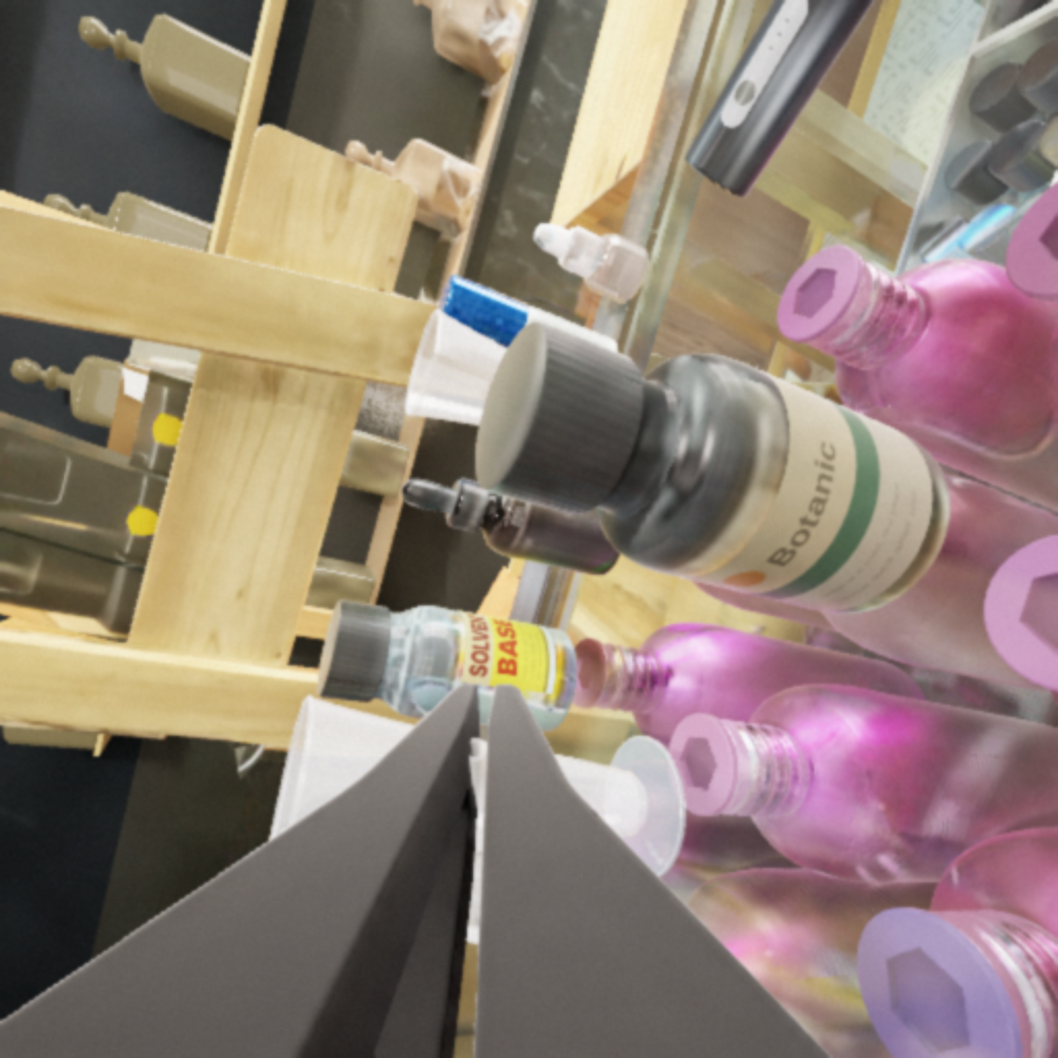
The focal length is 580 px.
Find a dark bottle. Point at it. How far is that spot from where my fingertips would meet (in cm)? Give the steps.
Where the fingertips would meet: pixel (488, 720), depth ~ 8.8 cm
Dark bottle: pixel (718, 476), depth ~ 11.4 cm
Ahead = object depth - fingertip depth = 11.4 - 8.8 = 2.6 cm
Right of the fingertips ~ 4.3 cm
Down from the fingertips ~ -3.9 cm
Total distance = sqrt(ahead**2 + right**2 + down**2) = sqrt(2.6**2 + 4.3**2 + (-3.9)**2) = 6.4 cm
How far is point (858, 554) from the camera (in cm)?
13.0
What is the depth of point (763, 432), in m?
0.12
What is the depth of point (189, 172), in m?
1.00
